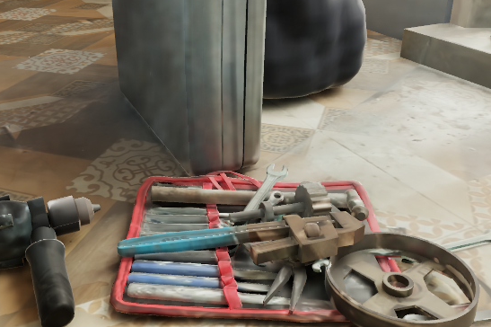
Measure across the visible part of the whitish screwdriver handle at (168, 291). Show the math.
Physical span ≈ 10.3 cm
Opposite edges: (127, 289), (224, 296)
Apparent span = sqrt((224 - 127)^2 + (296 - 289)^2) = 97 px
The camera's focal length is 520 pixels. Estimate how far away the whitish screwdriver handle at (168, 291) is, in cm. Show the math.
Depth = focal length * physical span / apparent span = 520 * 10.3 / 97 = 55.2 cm
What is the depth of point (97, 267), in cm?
61.9
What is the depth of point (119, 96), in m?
1.13
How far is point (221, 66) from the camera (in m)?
0.71
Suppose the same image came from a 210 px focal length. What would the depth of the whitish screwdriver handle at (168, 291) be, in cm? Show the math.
Depth = focal length * physical span / apparent span = 210 * 10.3 / 97 = 22.3 cm
